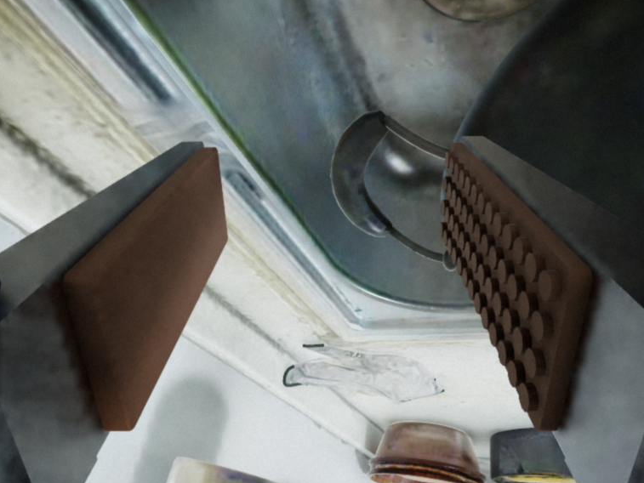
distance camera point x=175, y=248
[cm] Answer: The depth is 7.0 centimeters.
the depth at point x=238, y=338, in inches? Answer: It's roughly 17.8 inches from the lens.
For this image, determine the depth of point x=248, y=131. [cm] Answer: It's roughly 28.1 centimeters from the lens.
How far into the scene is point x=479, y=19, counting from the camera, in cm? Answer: Depth: 34.0 centimeters.
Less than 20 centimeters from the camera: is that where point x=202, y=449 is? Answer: no
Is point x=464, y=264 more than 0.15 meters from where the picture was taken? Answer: no
